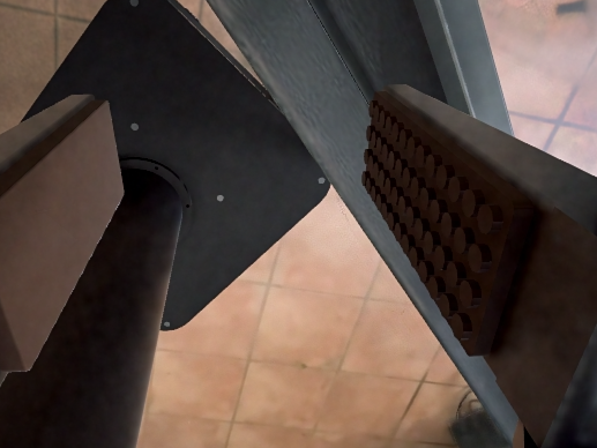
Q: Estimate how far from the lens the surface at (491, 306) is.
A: From the viewpoint of this photo, the surface at (491, 306) is 5.3 centimeters away.
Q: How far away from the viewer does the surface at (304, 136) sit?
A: The range from the camera to the surface at (304, 136) is 20.7 centimeters.
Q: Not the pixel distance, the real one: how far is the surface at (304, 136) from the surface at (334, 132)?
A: The distance of the surface at (304, 136) from the surface at (334, 132) is about 1.3 centimeters.
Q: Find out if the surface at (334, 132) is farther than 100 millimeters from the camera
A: Yep.
